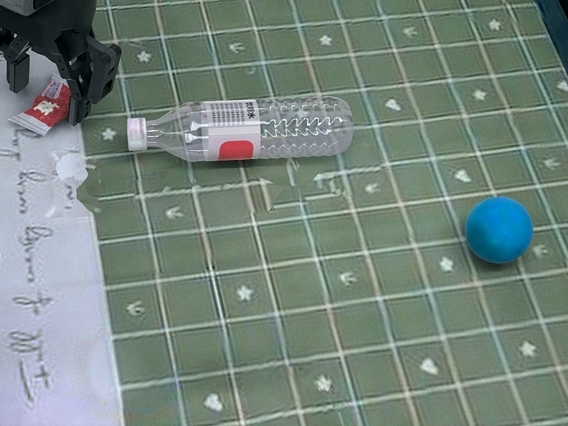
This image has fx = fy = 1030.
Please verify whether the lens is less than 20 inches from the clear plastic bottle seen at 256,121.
no
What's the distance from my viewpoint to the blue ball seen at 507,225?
I'd say 37.5 inches.
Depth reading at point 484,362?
It's about 37.2 inches away.
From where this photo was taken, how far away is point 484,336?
Maybe 37.7 inches.
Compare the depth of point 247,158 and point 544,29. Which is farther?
That would be point 544,29.
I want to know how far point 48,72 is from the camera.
Close to 41.5 inches.
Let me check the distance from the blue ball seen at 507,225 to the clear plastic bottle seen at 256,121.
They're about 10.0 inches apart.
